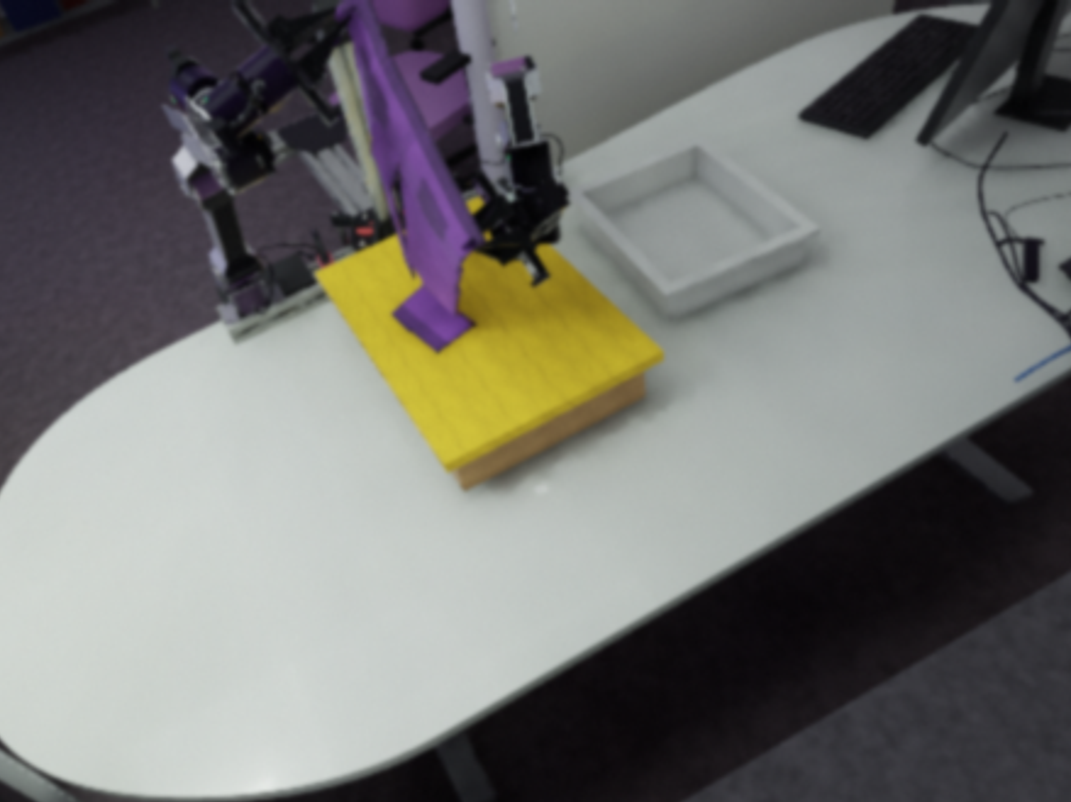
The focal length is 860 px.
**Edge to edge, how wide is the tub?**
~1.0 ft

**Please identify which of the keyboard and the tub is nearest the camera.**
the tub

